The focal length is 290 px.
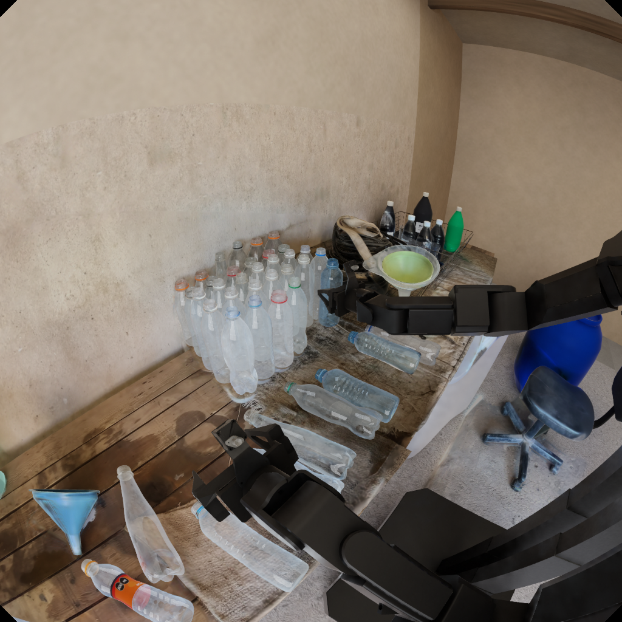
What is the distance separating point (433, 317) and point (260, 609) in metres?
0.644

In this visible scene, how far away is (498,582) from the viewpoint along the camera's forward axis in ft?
1.091

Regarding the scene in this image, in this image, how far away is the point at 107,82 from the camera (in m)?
0.369

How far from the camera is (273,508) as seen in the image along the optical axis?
0.261m

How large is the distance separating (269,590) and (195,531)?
0.540 feet

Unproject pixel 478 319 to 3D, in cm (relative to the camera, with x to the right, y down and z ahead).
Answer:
(35.5, 1.9, 55.7)

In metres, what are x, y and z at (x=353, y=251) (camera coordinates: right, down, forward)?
(0.145, -0.203, 0.990)

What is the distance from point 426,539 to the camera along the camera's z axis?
0.762m

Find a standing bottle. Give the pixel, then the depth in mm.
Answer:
[242, 355], 585 mm

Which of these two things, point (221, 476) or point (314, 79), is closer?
point (221, 476)

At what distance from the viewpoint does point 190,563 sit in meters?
0.334

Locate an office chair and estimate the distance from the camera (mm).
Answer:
(554,400), 991 mm

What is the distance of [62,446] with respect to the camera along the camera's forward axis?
0.471 m

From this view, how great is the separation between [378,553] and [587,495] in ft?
1.264

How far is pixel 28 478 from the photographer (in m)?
0.373

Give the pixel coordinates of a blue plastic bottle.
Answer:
[327, 277]

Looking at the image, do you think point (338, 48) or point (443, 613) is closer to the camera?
point (443, 613)

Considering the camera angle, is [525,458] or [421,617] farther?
[525,458]

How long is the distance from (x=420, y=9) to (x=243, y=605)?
2.596m

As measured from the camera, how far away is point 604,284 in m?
0.287

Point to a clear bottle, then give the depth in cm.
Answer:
(183,609), 23.7 cm
